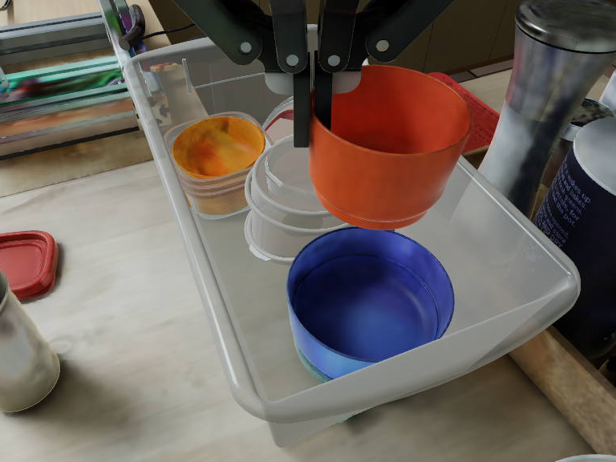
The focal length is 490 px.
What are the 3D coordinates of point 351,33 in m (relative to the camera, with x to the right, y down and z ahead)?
(0.016, -0.074, 0.184)

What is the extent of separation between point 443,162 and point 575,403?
0.663 ft

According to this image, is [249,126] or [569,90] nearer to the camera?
[569,90]

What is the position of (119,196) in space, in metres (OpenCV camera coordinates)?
(-0.176, -0.033, 0.455)

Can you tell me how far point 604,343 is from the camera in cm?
32.8

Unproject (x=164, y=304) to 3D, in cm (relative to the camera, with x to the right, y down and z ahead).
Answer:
(-11.0, 5.6, 37.4)

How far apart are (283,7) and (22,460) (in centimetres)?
29.9

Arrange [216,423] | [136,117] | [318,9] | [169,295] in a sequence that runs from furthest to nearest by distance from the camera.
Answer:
[318,9] → [136,117] → [169,295] → [216,423]

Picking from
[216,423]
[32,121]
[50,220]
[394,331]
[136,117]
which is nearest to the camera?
[216,423]

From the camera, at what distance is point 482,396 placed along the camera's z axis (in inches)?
13.06

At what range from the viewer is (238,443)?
1.002 feet

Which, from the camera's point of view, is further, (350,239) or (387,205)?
(350,239)

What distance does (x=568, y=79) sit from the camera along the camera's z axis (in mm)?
284

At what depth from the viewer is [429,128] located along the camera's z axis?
0.838ft

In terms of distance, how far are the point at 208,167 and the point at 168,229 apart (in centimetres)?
6.5

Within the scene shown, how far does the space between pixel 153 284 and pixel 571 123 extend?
0.351m

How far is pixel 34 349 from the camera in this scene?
29.6cm

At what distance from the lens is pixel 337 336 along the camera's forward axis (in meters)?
0.341

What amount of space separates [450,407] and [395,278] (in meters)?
0.096

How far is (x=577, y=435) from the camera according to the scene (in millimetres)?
316

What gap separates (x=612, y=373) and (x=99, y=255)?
1.258 feet

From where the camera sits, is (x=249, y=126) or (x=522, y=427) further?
(x=249, y=126)

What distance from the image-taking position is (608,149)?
276mm
